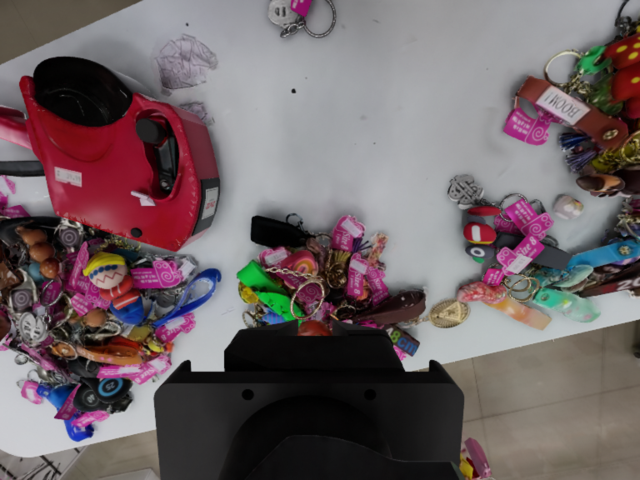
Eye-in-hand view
> How far is the point at (272,345) from where the picture was taken, in centimeters? A rough figure will do.
Around 10 cm
> Which has more distance from the camera: the red price labeller located at (145,194) or the blue loop key fob located at (212,274)?
The blue loop key fob
> Measure how far the blue loop key fob located at (212,274) and the point at (572,147) are from each other. (in centimeters) A rough figure will do.
Around 38 cm
> I'm trying to figure out if the point at (157,159) or the point at (383,353) is closer to the camera. Which?
The point at (383,353)
> What's the range from the camera to the point at (29,123), in centimeters? A rough figure will do.
Around 19 cm
> What distance separates the point at (572,147) from the camera, in centimeters? A rough figure will do.
Around 22 cm
> How far away from the viewer does the point at (265,427) sit, in centimeters? A rough figure will do.
Around 7 cm
